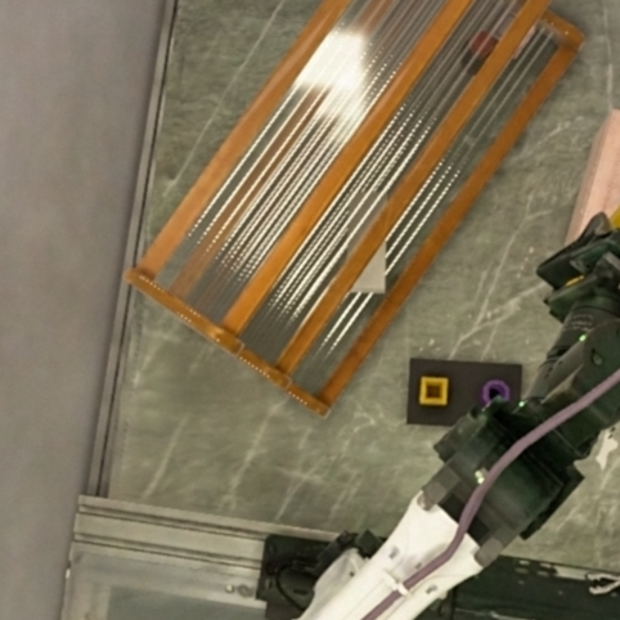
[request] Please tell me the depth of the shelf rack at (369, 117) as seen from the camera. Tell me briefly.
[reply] I'd say 107 centimeters.
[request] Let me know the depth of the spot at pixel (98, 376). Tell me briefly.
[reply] The spot at pixel (98, 376) sits about 136 centimeters away.
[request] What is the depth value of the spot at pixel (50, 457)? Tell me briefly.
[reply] Roughly 122 centimeters.
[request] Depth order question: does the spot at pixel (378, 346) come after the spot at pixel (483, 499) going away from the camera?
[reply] Yep
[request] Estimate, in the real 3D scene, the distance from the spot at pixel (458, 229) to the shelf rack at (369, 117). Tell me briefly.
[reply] They're about 31 centimeters apart.
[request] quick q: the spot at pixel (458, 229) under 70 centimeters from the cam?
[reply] Nope
